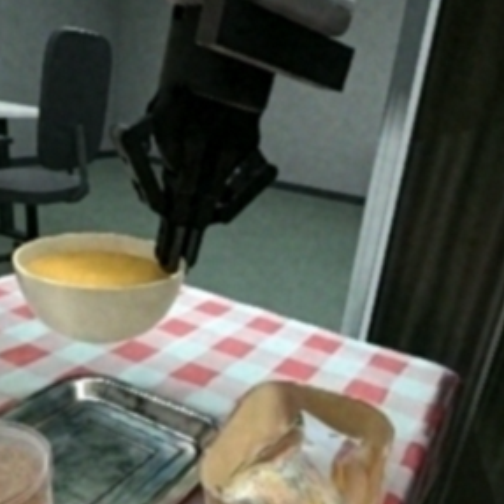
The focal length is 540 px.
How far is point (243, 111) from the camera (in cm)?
37.3
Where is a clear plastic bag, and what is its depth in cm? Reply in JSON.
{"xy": [276, 478], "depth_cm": 34.4}
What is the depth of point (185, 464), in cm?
43.2
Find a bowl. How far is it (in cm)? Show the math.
Location: (71, 315)
Opposite edges: (19, 288), (180, 288)
Size in pixels = 180 - 19 = 161 px
Actual size ≈ 10.4 cm
Depth = focal length × actual size / size in pixels = 540 × 10.4 / 161 = 34.9 cm
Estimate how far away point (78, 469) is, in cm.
41.3
